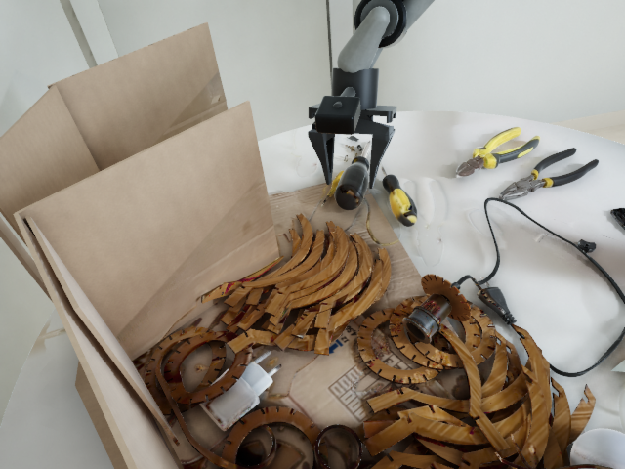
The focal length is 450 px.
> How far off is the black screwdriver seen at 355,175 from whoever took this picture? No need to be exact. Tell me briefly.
Roughly 60 cm from the viewpoint.
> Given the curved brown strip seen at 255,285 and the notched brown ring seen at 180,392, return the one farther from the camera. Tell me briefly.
Looks like the curved brown strip.
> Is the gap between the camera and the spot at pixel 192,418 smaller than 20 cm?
nope
